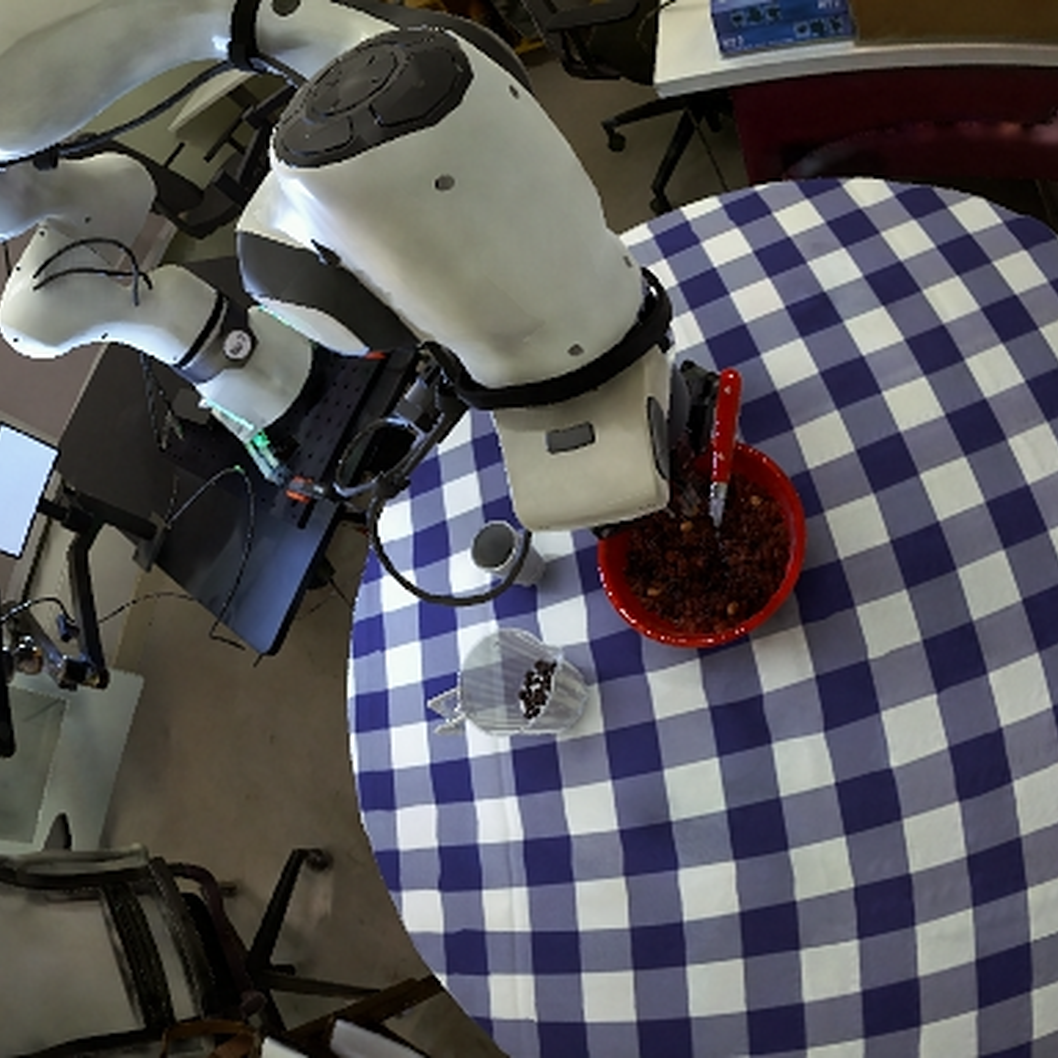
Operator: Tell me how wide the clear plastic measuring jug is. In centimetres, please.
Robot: 10.0
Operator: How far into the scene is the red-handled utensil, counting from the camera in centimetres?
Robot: 44.5
